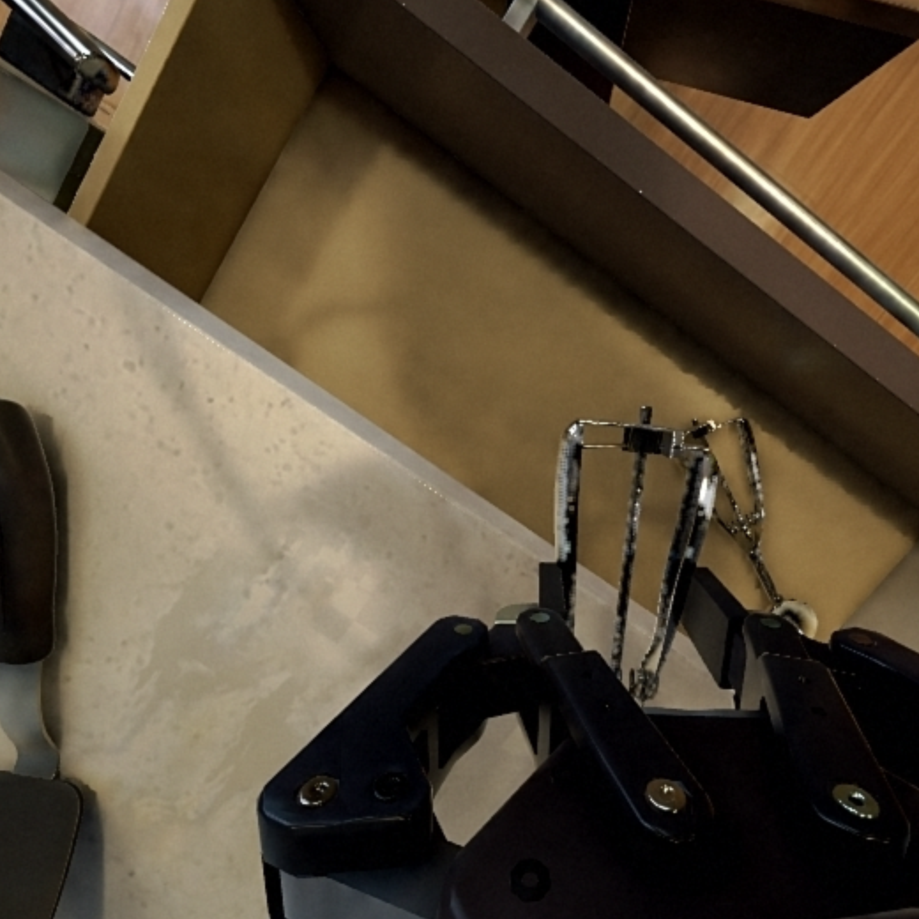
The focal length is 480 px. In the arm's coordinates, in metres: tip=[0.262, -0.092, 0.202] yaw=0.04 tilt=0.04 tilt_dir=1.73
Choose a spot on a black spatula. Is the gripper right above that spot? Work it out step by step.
Black spatula: at (2, 886)
Where the gripper would land: (571, 475)
Gap right in the picture ~ -0.276 m
Gap up in the picture ~ -0.169 m
Picture right, in the arm's axes = (cos(yaw), sin(yaw)) = (cos(0.04), sin(0.04)) = (0.999, 0.040)
Picture up, in the arm's axes = (-sin(yaw), cos(yaw)) = (-0.040, 0.999)
Move = gap right * picture right + gap up * picture up = -0.276 * (0.999, 0.040) + (-0.169) * (-0.040, 0.999) = (-0.269, -0.180) m
Target = tip + move = (0.262, -0.092) + (-0.269, -0.180) = (-0.007, -0.272) m
Distance to move = sqrt((-0.269)**2 + (-0.180)**2) = 0.324 m
Lined up (within 0.02 m)? 0.324 >= 0.02, so no
